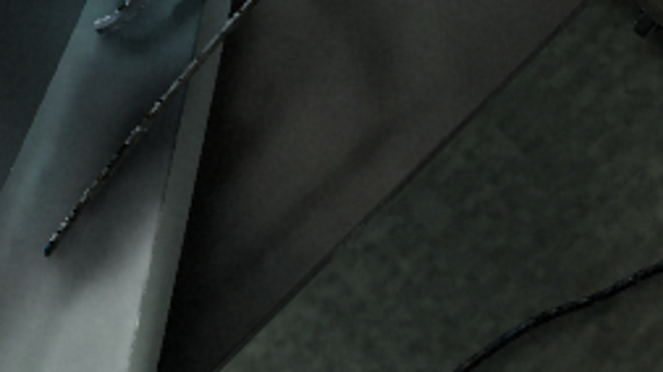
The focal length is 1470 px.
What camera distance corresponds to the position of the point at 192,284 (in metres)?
0.858

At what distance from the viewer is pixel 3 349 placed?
0.768m

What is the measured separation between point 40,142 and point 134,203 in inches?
2.39

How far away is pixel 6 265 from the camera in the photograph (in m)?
0.779

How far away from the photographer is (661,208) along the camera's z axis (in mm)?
1675

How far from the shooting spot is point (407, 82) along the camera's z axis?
88.7 cm

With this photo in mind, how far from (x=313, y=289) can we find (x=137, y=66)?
882 mm

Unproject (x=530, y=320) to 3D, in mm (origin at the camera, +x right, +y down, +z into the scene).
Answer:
(223, 152, 1637)

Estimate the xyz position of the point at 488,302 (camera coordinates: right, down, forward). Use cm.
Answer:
(17.8, 13.2, 165.5)

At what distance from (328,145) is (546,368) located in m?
0.826

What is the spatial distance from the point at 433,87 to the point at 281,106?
3.62 inches

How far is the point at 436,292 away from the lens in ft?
5.445

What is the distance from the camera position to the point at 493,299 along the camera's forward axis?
1.655m

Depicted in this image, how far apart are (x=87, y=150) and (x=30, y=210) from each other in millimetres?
44

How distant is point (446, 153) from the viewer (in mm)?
1701

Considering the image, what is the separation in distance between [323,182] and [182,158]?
94 millimetres

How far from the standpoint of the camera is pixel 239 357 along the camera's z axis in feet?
5.410

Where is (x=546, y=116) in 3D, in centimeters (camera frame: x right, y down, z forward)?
(25.1, -8.2, 170.8)
